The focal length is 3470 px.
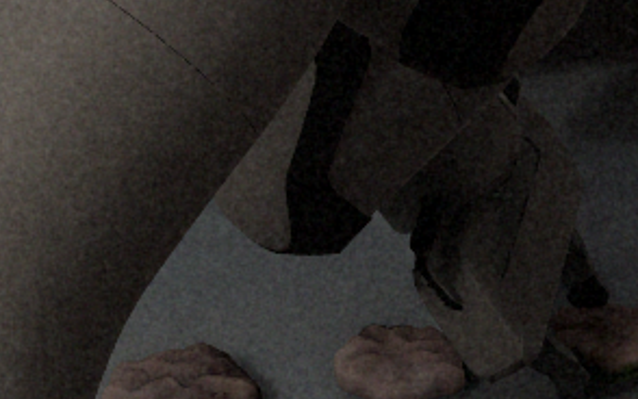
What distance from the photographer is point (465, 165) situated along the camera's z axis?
6.004ft

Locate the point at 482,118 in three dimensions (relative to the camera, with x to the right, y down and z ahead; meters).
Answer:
(0.087, -0.043, 1.837)

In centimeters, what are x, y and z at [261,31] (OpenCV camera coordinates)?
(-2.1, -6.0, 124.6)

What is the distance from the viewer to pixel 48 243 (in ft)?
4.000

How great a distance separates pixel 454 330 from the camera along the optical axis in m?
1.807

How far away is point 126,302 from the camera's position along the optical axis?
4.110 ft

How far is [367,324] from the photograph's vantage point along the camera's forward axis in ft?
6.424

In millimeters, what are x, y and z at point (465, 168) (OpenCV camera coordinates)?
(77, -17, 1830)

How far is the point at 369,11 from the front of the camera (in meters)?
1.347

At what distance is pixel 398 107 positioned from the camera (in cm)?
171.5

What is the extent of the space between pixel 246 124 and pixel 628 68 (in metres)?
0.972

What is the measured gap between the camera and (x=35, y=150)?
4.009 feet

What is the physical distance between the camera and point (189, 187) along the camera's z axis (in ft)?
4.107
